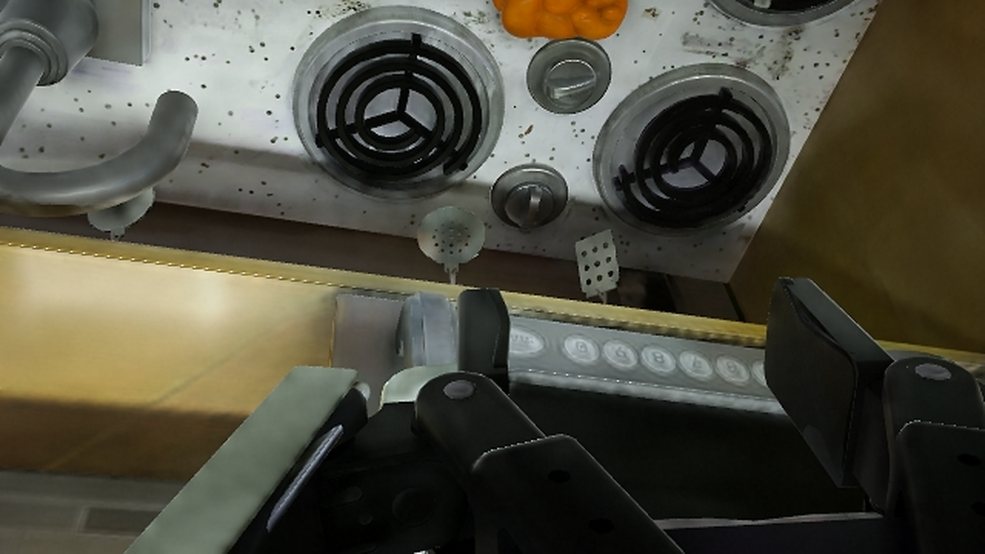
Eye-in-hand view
Check: the tap spout located at (x=177, y=116) lies to the left of the end effector? Return a boolean. -> true
Check: the hanging perforated disc located at (x=473, y=243) lies to the left of the end effector? Return a boolean. -> true
Check: the surface at (x=20, y=73) lies to the left of the end effector? Return a boolean. -> true
Check: the surface at (x=162, y=330) lies to the left of the end effector? Return a boolean. -> true
